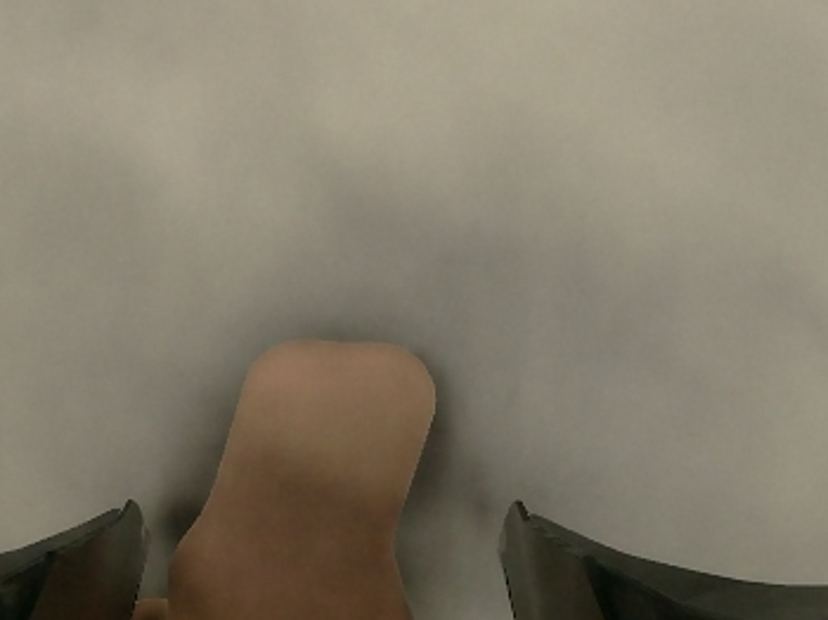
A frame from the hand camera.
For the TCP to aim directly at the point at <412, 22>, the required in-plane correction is two centimetres to the right and eight centimetres up.
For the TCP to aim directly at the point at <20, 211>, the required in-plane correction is seven centimetres to the left and five centimetres up.
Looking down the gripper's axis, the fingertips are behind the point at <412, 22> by six centimetres.
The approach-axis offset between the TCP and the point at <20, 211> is four centimetres.
